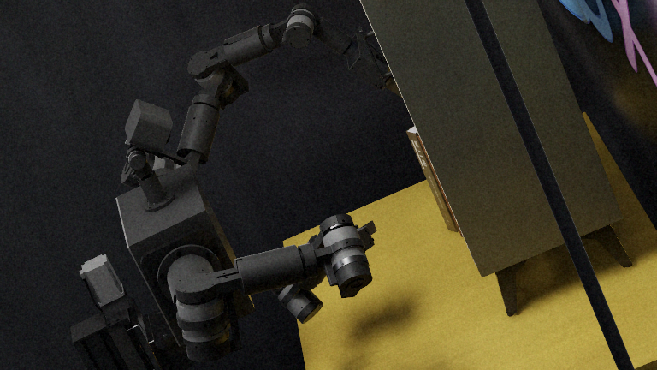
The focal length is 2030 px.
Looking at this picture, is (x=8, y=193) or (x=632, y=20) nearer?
(x=632, y=20)

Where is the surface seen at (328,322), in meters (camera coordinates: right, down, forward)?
(0.001, 0.305, 4.505)

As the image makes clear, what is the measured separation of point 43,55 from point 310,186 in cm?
81.1

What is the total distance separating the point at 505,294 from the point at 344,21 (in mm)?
1382

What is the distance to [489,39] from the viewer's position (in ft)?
9.531

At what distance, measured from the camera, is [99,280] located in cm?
417.3

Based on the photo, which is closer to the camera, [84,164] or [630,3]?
[630,3]

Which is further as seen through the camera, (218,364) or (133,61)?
(218,364)

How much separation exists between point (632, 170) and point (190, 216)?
59.47 inches

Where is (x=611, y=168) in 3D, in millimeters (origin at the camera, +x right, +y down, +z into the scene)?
(642, -38, 4606)

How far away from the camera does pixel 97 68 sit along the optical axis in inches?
212.40

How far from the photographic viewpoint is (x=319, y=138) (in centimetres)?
551.3

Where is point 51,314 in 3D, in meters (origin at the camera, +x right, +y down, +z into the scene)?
(-0.771, 0.361, 5.653)

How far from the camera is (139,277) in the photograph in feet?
18.502

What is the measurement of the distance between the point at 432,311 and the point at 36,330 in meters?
1.678

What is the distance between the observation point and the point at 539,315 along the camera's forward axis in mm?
4154

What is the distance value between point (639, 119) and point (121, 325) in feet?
4.201

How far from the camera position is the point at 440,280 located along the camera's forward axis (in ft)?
14.645

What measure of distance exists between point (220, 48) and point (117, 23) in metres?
0.775

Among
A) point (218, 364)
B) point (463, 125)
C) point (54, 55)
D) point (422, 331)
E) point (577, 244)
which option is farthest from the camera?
point (218, 364)

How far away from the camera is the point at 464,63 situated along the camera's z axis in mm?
3954

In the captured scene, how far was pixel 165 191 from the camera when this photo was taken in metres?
4.213

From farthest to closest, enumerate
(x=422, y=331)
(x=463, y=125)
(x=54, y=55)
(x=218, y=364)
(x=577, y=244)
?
(x=218, y=364) → (x=54, y=55) → (x=422, y=331) → (x=463, y=125) → (x=577, y=244)
